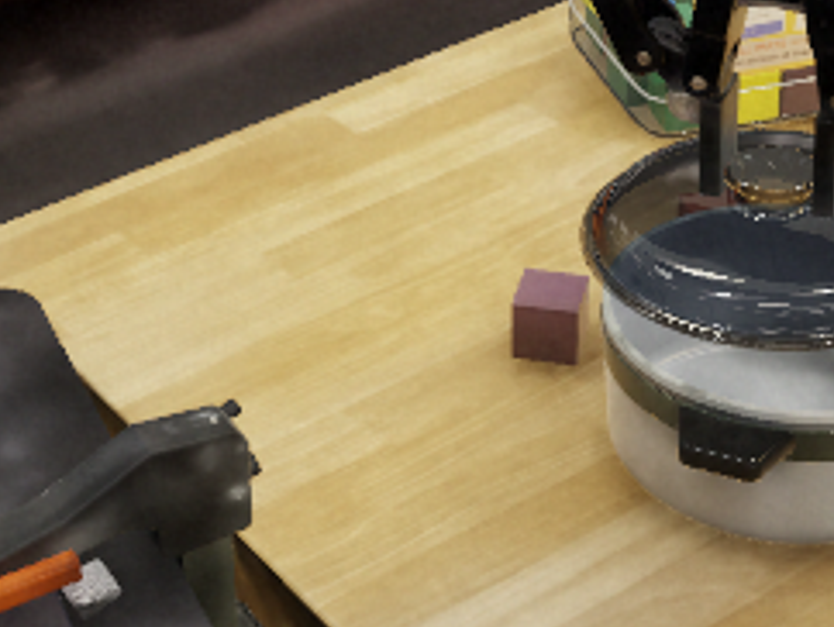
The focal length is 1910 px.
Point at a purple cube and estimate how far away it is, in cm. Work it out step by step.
Position in the image: (546, 329)
Endpoints: (549, 272), (549, 360)
Size in pixels = 360 - 272 = 88 px
Real size ~ 3.4 cm
Distance from the camera = focal length * real size / size in pixels = 1910 * 3.4 / 88 = 73.8 cm
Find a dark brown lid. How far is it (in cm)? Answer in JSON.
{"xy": [677, 239], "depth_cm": 62.4}
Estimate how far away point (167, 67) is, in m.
2.549
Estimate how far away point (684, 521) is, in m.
0.657
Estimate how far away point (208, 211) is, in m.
0.858
